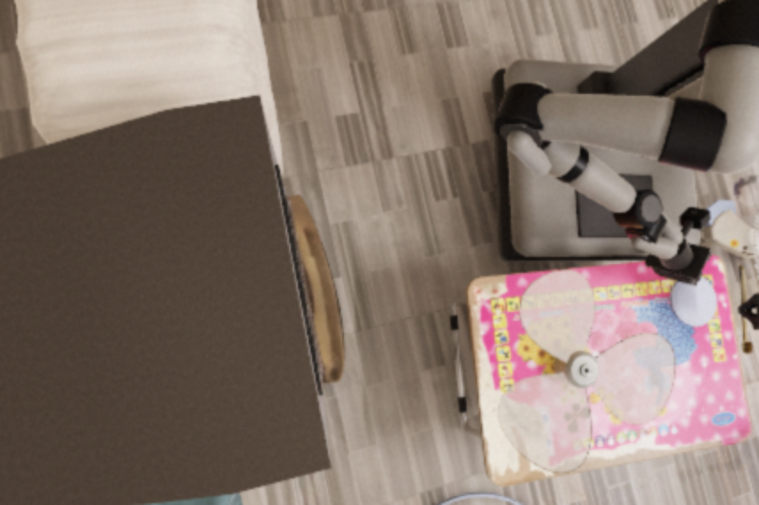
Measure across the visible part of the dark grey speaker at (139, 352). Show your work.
Actual size: about 38.9 cm
Endpoints: (112, 125), (157, 502)
Size in the image = sqrt((157 - 112)^2 + (502 - 125)^2) = 380 px
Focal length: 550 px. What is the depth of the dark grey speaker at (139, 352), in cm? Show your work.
Distance = focal length * actual size / size in the image = 550 * 38.9 / 380 = 56.3 cm
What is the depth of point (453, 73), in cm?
147.2
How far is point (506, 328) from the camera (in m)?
1.095
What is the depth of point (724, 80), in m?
0.678
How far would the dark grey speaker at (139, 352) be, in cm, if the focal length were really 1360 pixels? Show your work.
Distance = focal length * actual size / size in the image = 1360 * 38.9 / 380 = 139.2 cm
